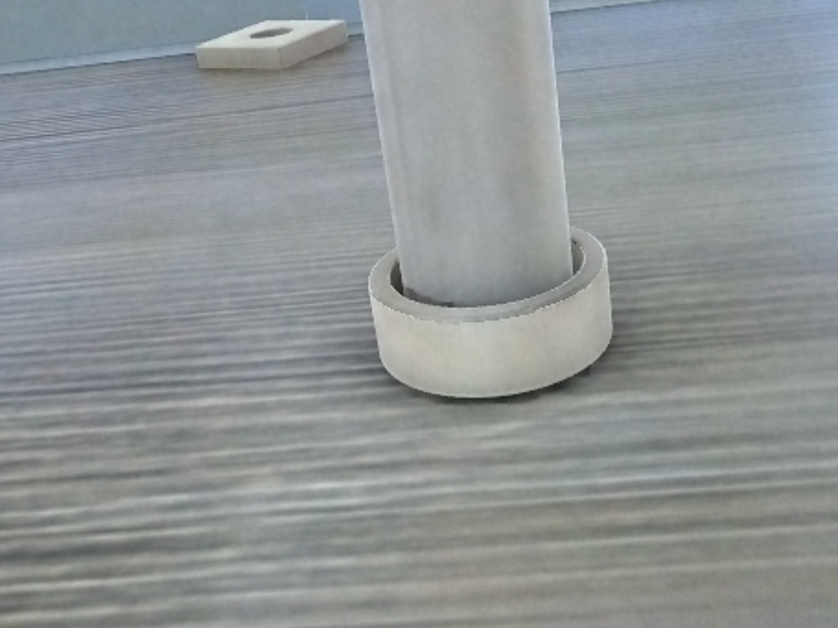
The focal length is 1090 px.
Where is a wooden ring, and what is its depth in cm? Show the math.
Location: (582, 312)
Edge pixels: (376, 330), (609, 303)
Span in pixels = √((609 - 376)² + (330 - 303)²) = 235 px
True span ≈ 3.9 cm
Distance from the camera = focal length · true span / span in pixels = 1090 · 3.9 / 235 = 18.1 cm
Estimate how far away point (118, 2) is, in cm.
145.7
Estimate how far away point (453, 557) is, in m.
0.140
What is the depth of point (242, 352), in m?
0.202
